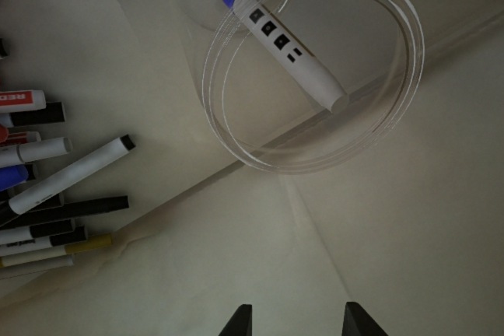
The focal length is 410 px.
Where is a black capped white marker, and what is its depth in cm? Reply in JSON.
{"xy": [45, 187], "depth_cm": 33.6}
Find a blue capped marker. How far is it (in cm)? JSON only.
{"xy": [316, 78], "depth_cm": 22.2}
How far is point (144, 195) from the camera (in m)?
0.40
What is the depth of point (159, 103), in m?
0.34
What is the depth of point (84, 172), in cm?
34.1
